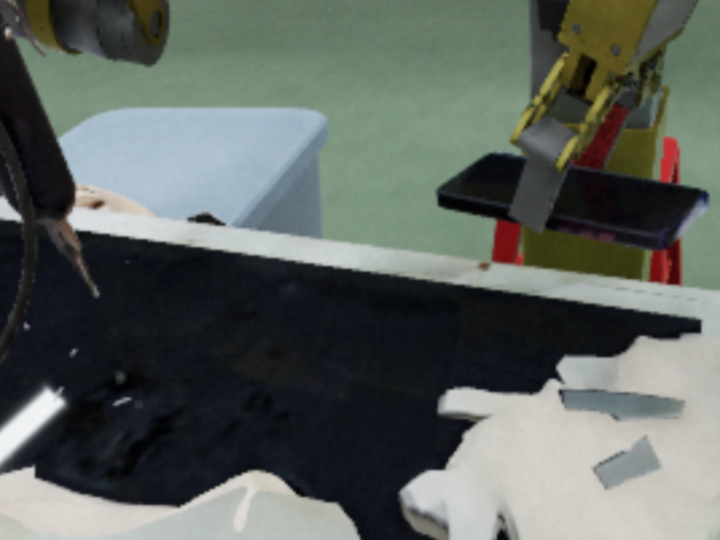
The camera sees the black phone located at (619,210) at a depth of 42 centimeters.
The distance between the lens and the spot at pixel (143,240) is 67 centimeters.
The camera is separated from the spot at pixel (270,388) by 49 centimeters.
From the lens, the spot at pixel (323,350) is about 51 centimeters away.
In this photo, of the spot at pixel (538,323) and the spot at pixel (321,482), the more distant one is the spot at pixel (538,323).
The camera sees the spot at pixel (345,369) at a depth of 49 centimeters.
